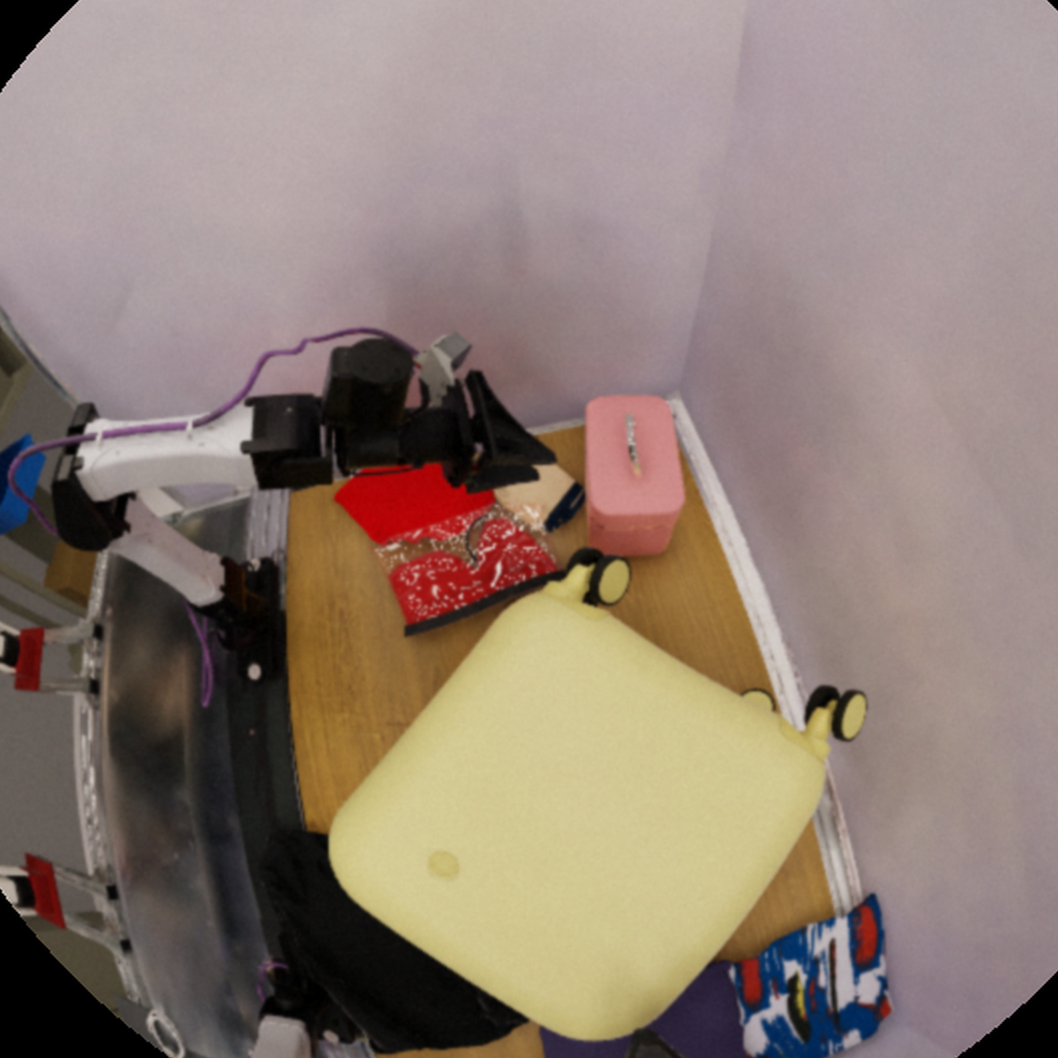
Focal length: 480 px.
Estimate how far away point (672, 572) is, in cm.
68.3
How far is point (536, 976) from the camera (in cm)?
24.9
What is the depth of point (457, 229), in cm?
51.0
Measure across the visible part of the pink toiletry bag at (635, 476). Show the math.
True span ≈ 23.0 cm
Edges: (635, 394), (635, 554)
Span in the image = 554 - 394 = 160 px
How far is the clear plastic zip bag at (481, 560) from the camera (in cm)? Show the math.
True span ≈ 24.7 cm
Edges: (391, 591), (550, 537)
Span in the image = sqrt((550 - 391)^2 + (591 - 537)^2) = 168 px
Depth = focal length * true span / span in the image = 480 * 24.7 / 168 = 70.6 cm
